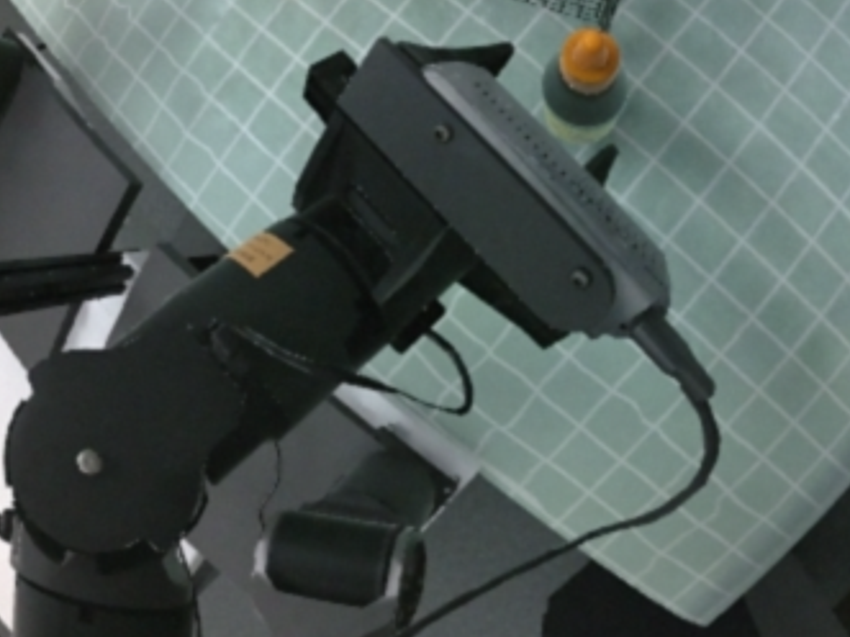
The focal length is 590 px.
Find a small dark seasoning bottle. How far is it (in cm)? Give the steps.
Position in the image: (581, 109)
Opposite edges: (542, 92), (623, 106)
Span in the image = √((623 - 542)² + (106 - 92)²) = 82 px
Real span ≈ 5.0 cm
Depth = focal length · real span / span in the image = 590 · 5.0 / 82 = 36.0 cm
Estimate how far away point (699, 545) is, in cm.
43.7
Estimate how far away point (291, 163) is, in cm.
47.0
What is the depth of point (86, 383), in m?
0.122
